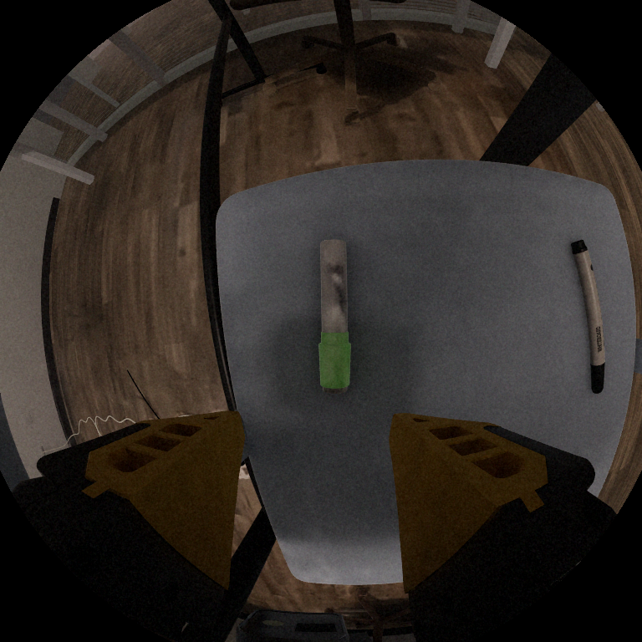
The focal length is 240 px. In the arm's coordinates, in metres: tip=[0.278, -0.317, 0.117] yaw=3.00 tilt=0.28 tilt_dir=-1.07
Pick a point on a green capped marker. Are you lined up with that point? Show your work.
Green capped marker: pixel (328, 265)
Where the gripper would land: (335, 384)
Offset right in the picture ~ -0.004 m
Offset up in the picture ~ 0.072 m
Picture right, in the arm's axes = (cos(yaw), sin(yaw)) = (cos(3.00), sin(3.00)) = (-0.990, 0.141)
Picture up, in the arm's axes = (-sin(yaw), cos(yaw)) = (-0.141, -0.990)
Move = offset right * picture right + offset up * picture up = -0.004 * (-0.990, 0.141) + 0.072 * (-0.141, -0.990) = (-0.006, -0.072) m
New position = tip + move = (0.278, -0.317) + (-0.006, -0.072) = (0.272, -0.389) m
Distance to move = sqrt((-0.006)**2 + (-0.072)**2) = 0.072 m
Lined up (within 0.02 m)? 0.072 >= 0.02, so no
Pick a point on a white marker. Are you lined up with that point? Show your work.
White marker: pixel (596, 317)
Where the gripper would land: (335, 384)
Offset right in the picture ~ 0.227 m
Offset up in the picture ~ 0.042 m
Picture right, in the arm's axes = (cos(yaw), sin(yaw)) = (cos(3.00), sin(3.00)) = (-0.990, 0.141)
Picture up, in the arm's axes = (-sin(yaw), cos(yaw)) = (-0.141, -0.990)
Move = offset right * picture right + offset up * picture up = 0.227 * (-0.990, 0.141) + 0.042 * (-0.141, -0.990) = (-0.231, -0.010) m
New position = tip + move = (0.278, -0.317) + (-0.231, -0.010) = (0.047, -0.327) m
Distance to move = sqrt((-0.231)**2 + (-0.010)**2) = 0.231 m
Lined up (within 0.02 m)? 0.231 >= 0.02, so no
